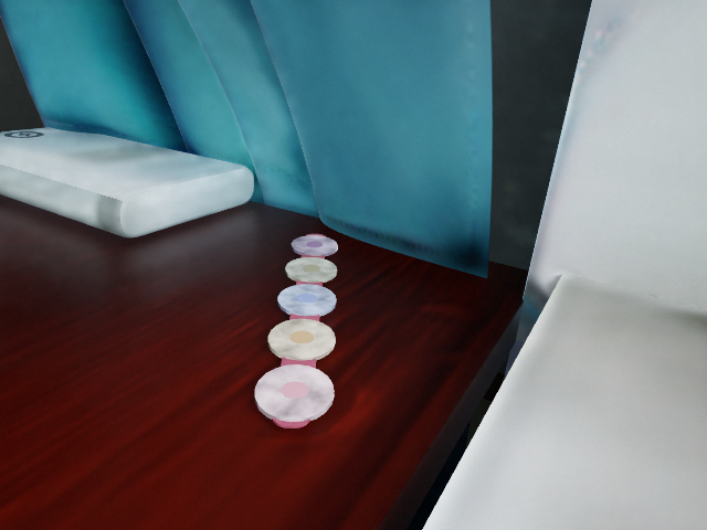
(1) Give the depth of the white power bank at column 40, row 173 relative to the camera.
Solution: roughly 23.2 centimeters
(2) What distance separates pixel column 127, row 448 from the camera?
Solution: roughly 11.1 centimeters
(3) What depth would a depth sensor at the camera report for pixel column 457, row 274?
Solution: roughly 20.7 centimeters
(4) In the actual world, the white power bank at column 40, row 173 is how far from pixel column 128, row 167?
Solution: roughly 3.6 centimeters
